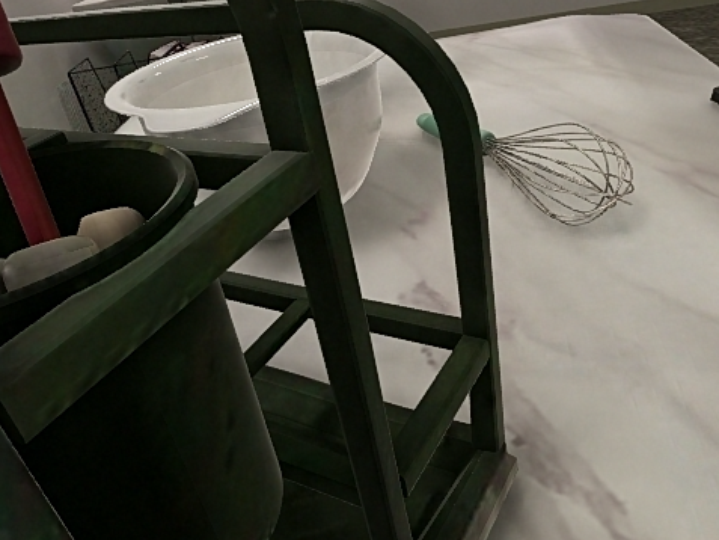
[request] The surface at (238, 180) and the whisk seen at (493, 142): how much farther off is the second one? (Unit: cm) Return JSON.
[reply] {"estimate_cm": 42.6}
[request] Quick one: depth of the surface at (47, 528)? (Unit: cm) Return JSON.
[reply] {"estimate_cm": 9.0}
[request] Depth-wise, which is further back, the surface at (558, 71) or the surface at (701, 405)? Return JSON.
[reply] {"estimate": "surface at (558, 71)"}
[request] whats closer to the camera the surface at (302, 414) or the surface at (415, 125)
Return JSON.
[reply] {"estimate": "surface at (302, 414)"}
